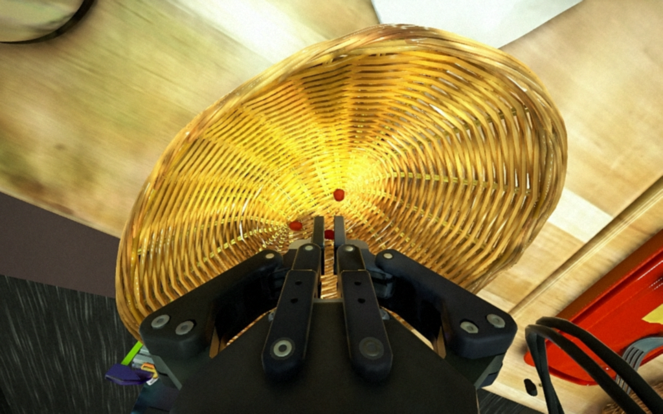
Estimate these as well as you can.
Operator: Estimate the real-world distance between the wicker basket at 334,82 and the spot at pixel 543,228. Answer in centimetres. Return JSON.
Robot: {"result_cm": 20.6}
Operator: Figure out the depth difference between the wicker basket at 334,82 and the closer spot at pixel 257,358
Answer in centimetres. Return JSON.
Robot: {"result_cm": 4.0}
Operator: Can you estimate how far the spot at pixel 458,396 is from the spot at pixel 265,149? Answer in centimetres. Return JSON.
Robot: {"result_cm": 14.5}
Operator: What distance is there between the spot at pixel 366,402 and the spot at pixel 589,268? Answer in centimetres. Return JSON.
Robot: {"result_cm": 26.8}
Operator: Camera-to-spot at pixel 265,149 range? Answer in centimetres. Return JSON.
Robot: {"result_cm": 15.5}
